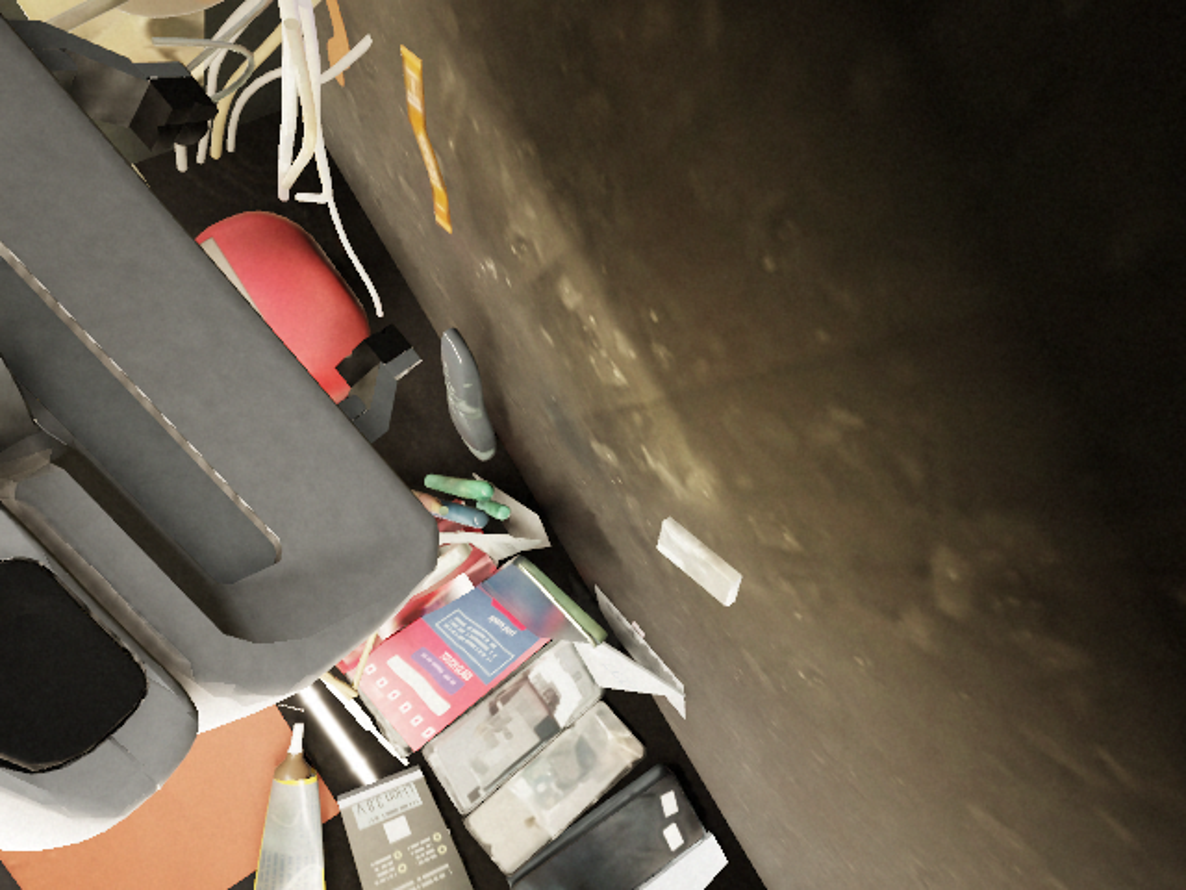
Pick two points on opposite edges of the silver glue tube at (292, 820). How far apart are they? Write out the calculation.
True span ≈ 4.4 cm
Endpoints: (265, 820), (320, 820)
Apparent span = 320 - 265 = 55 px
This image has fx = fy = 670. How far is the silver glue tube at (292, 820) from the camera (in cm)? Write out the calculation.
Depth = focal length * true span / apparent span = 670 * 4.4 / 55 = 53.6 cm
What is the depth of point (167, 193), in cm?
56.9
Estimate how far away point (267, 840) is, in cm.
55.6
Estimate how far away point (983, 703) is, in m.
0.243
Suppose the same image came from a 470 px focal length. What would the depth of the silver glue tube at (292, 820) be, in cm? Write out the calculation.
Depth = focal length * true span / apparent span = 470 * 4.4 / 55 = 37.6 cm
